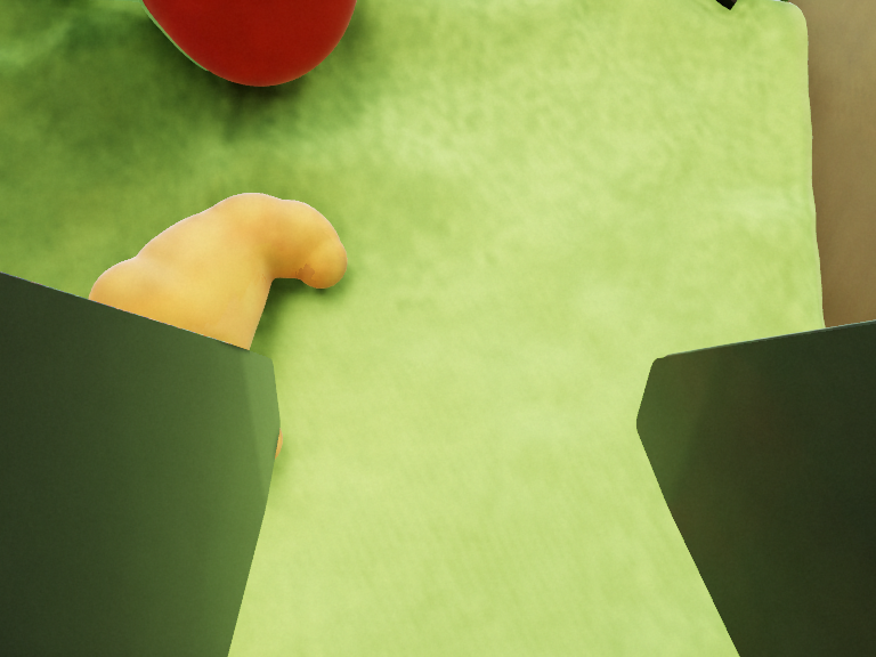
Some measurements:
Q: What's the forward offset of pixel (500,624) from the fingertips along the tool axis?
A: 1.4 centimetres
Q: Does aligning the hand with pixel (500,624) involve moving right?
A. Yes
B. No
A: A. Yes
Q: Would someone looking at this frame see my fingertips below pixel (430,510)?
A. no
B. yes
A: A. no
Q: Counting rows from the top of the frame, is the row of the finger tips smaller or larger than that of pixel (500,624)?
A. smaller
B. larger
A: A. smaller
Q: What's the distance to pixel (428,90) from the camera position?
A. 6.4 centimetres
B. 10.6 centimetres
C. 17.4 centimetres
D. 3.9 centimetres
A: C. 17.4 centimetres
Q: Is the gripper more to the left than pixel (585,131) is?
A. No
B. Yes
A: B. Yes
